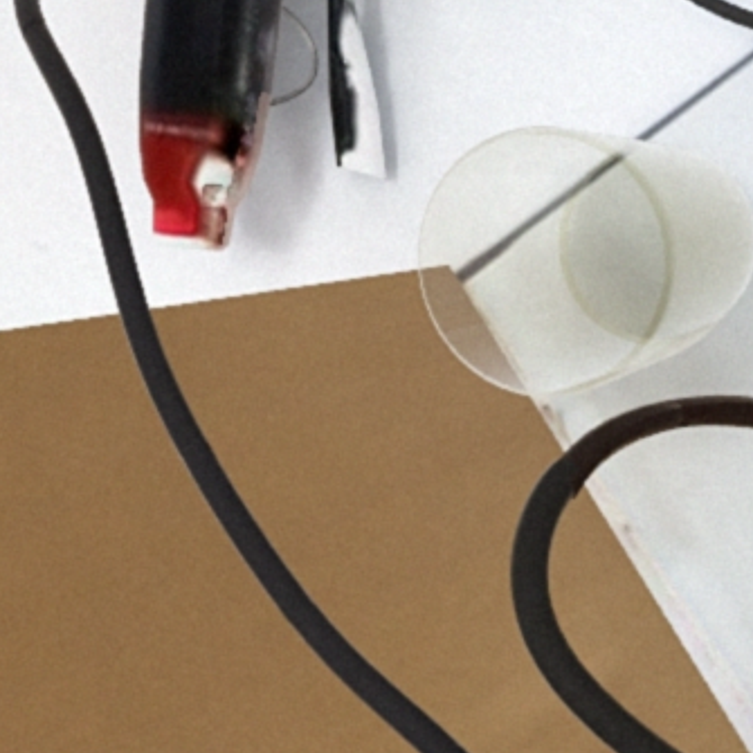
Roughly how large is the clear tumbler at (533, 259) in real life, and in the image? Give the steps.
Real span ≈ 10.0 cm
Opposite edges: (418, 240), (743, 294)
Span in pixels = √((743 − 418)² + (294 − 240)²) = 329 px
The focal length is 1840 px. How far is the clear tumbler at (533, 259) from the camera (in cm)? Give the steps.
Depth = focal length × real span ÷ span in pixels = 1840 × 10.0 ÷ 329 = 55.9 cm
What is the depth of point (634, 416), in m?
0.34
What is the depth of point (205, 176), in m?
0.59
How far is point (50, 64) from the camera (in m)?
0.41
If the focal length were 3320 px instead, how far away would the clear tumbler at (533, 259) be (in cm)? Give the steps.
Depth = focal length × real span ÷ span in pixels = 3320 × 10.0 ÷ 329 = 100.9 cm
